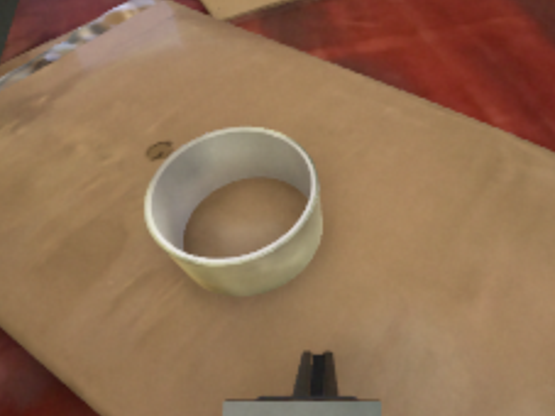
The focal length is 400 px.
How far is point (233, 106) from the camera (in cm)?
31.4
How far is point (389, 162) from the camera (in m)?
0.281
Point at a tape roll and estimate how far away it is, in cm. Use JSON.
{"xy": [174, 192], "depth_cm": 22.9}
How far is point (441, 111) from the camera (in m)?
0.325
